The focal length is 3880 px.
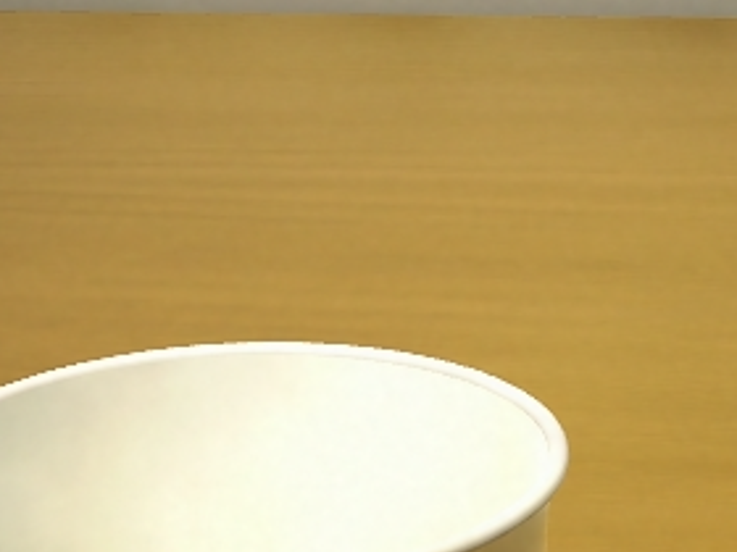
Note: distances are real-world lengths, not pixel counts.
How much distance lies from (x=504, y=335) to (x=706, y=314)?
4.6 centimetres

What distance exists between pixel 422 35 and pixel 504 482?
620mm

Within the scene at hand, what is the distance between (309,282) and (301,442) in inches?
14.84

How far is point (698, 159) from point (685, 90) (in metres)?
0.066

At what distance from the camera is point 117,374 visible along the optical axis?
1.737ft

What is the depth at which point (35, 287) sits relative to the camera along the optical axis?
3.012 feet

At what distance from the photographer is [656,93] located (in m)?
1.048

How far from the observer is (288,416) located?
0.532m

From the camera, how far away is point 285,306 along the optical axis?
2.930 ft

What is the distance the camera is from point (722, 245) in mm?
916

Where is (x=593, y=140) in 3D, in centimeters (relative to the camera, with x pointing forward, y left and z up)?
(100.8, -5.8, 3.5)

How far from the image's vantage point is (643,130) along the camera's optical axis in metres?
1.014

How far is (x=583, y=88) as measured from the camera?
105.8 centimetres

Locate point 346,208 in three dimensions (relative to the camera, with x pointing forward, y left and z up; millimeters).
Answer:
(963, 6, 17)

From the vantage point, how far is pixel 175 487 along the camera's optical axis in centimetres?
53.4

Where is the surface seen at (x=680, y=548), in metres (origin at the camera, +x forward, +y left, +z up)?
(0.737, -0.059, -0.052)
